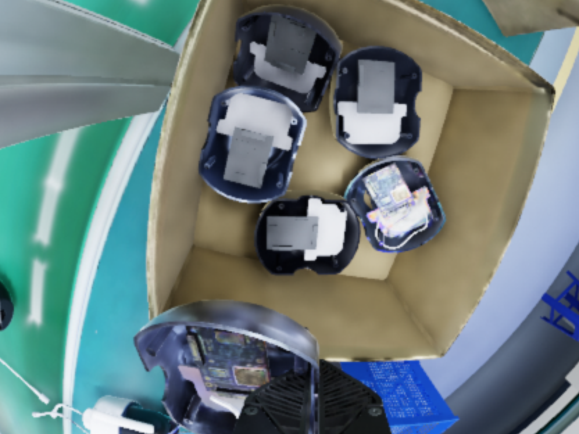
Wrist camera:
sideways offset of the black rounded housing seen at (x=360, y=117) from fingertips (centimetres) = right: 4.4
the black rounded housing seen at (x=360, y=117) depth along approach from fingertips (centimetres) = 14.8
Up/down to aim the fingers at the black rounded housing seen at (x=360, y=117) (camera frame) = up
